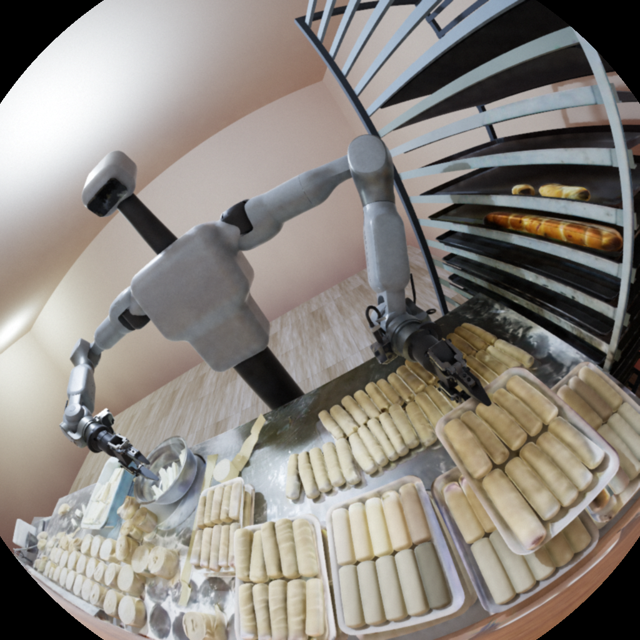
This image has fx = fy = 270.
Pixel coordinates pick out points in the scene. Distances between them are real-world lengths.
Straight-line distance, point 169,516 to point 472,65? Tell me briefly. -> About 134.1 cm, straight-line.
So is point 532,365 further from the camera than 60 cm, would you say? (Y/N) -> N.
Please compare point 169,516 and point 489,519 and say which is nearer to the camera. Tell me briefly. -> Point 489,519 is nearer.
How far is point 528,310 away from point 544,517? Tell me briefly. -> The distance is about 58.2 cm.
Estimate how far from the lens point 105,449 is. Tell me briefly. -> Close to 41.4 cm.
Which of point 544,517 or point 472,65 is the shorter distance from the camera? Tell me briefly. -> Point 544,517 is the nearer one.
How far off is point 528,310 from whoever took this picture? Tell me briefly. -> It's about 54.9 cm away.
